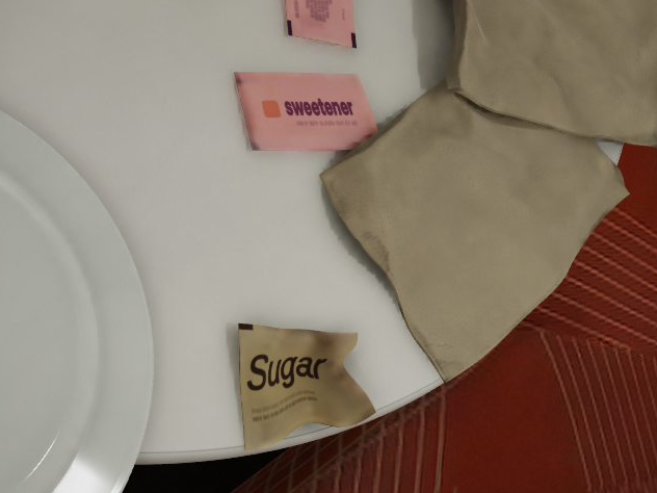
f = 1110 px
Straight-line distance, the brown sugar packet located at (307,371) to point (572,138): 20.6 cm.
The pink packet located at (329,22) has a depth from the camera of 48.4 cm.
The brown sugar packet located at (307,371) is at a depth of 42.6 cm.
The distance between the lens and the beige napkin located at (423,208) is 46.9 cm.
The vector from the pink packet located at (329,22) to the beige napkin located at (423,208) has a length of 9.2 cm.
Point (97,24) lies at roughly 42.6 cm from the camera.
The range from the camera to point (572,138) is 55.0 cm.
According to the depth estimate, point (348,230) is 46.4 cm from the camera.
